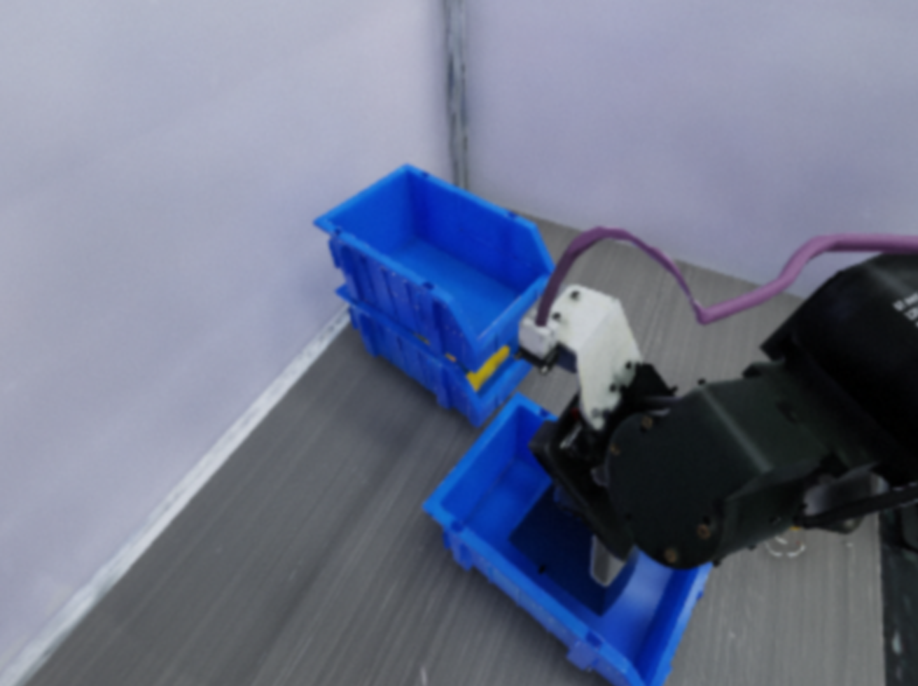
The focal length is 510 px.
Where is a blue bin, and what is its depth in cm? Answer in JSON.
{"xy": [468, 250], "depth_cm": 65.9}
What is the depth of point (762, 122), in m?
0.712
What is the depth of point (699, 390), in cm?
18.8
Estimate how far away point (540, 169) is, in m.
0.930
